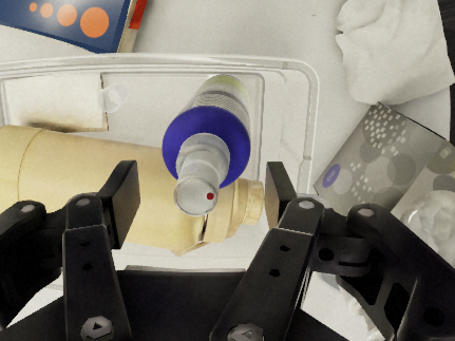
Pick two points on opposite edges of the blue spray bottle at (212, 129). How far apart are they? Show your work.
Real size ≈ 4.5 cm
Opposite edges: (172, 121), (251, 137)
Size in pixels = sqrt((251 - 172)^2 + (137 - 121)^2) = 81 px
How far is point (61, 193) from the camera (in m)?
0.255
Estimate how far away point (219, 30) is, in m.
0.302
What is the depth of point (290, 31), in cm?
30.2
